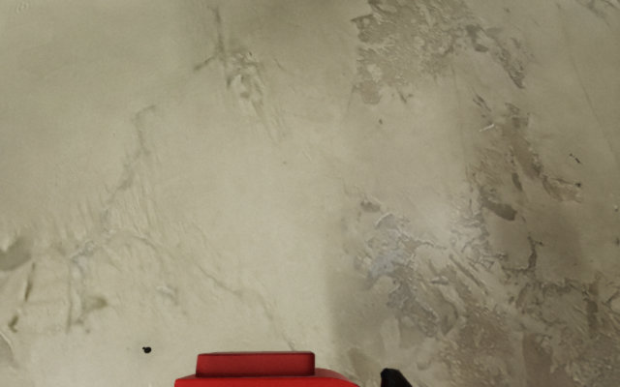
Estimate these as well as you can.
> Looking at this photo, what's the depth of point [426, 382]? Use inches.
Depth: 6.8 inches.
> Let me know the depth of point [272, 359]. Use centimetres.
About 7.7 centimetres.
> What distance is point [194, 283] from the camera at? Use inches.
About 7.1 inches.
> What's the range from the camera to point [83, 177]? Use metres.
I'd say 0.195 metres.
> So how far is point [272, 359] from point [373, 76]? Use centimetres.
Estimated: 19.9 centimetres.
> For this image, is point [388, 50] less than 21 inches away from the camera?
Yes.
